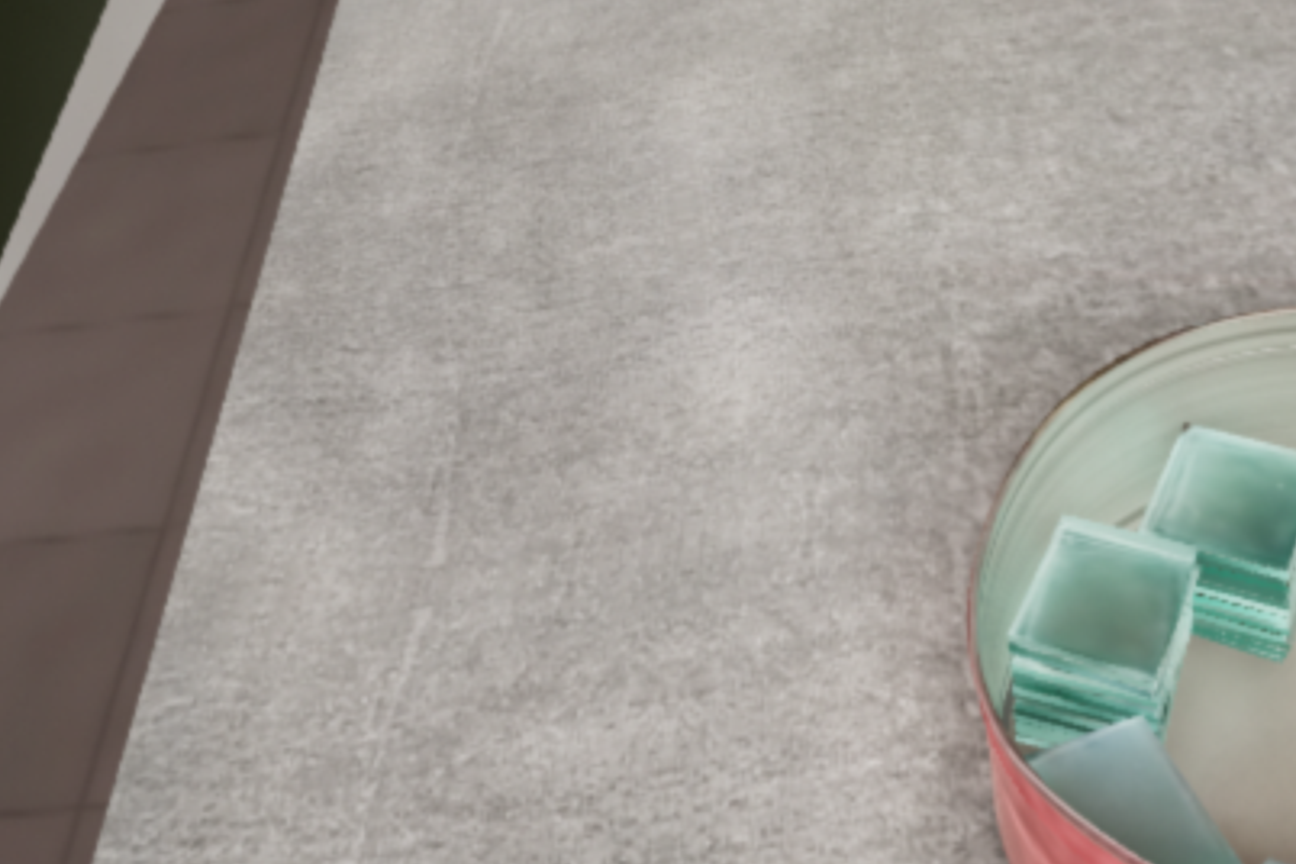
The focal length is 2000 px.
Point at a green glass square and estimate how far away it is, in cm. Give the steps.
Location: (1123, 585)
Edges: (1035, 574), (1176, 615)
Size in pixels = sqrt((1176 - 1035)**2 + (615 - 574)**2) = 147 px
Physical size ~ 4.4 cm
Distance = focal length * physical size / size in pixels = 2000 * 4.4 / 147 = 59.9 cm
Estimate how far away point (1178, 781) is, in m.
0.56
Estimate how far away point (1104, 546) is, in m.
0.61
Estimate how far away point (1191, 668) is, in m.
0.63
